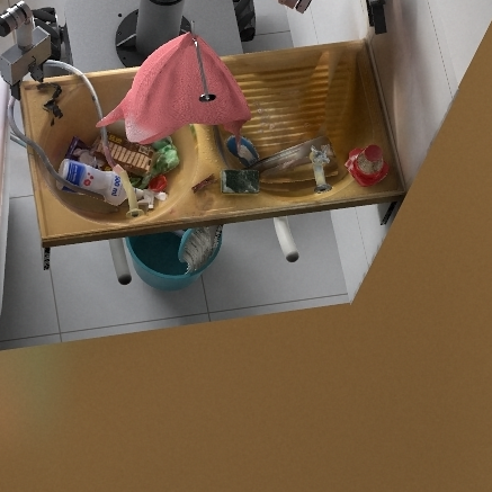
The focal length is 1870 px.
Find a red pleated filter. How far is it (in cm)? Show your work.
Location: (368, 171)
Edges: (358, 148), (376, 183)
Size in the image = sqrt((376 - 358)^2 + (183 - 148)^2) = 39 px
True size ≈ 10.7 cm
Depth = focal length * true size / size in the image = 1870 * 10.7 / 39 = 513.1 cm
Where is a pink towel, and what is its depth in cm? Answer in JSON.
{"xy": [161, 108], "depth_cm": 451.4}
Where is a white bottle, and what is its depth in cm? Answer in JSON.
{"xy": [94, 176], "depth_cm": 502.0}
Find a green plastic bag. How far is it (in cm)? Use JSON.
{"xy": [162, 153], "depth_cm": 510.2}
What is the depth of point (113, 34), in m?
5.724
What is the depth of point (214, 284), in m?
5.765
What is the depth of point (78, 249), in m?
5.789
